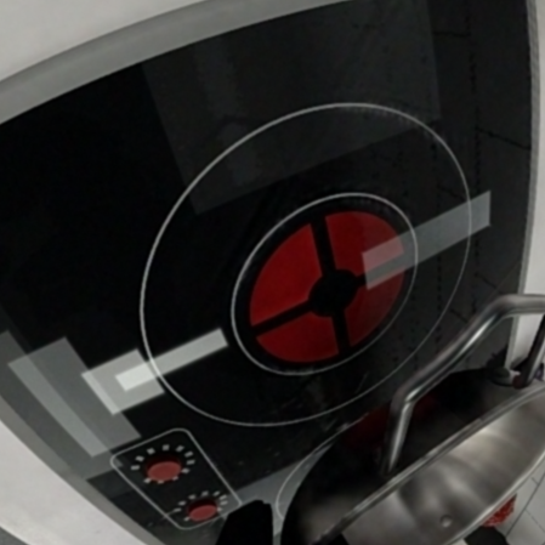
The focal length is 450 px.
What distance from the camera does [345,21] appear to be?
8.8 cm

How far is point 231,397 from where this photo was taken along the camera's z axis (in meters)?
0.133

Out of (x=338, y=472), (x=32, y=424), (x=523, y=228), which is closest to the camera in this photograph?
(x=338, y=472)

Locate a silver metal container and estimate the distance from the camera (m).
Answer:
[412, 509], 0.137 m

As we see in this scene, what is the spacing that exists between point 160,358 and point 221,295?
0.080ft

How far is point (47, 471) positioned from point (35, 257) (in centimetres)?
8.3

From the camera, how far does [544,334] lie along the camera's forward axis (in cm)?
6.8

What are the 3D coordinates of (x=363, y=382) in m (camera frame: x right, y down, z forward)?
(0.033, 0.040, 0.156)

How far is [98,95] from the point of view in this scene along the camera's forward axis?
0.078 metres

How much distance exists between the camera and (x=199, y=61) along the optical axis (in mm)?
82

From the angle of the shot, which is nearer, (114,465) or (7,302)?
(7,302)

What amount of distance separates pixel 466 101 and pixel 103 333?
0.382 ft

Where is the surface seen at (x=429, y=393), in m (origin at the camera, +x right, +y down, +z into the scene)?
(0.033, 0.026, 0.088)

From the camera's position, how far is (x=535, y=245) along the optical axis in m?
0.169

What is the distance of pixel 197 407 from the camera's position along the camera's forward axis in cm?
13.0

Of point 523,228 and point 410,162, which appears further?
point 523,228

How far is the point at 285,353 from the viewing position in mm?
132

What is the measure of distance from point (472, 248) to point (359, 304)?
0.047 m
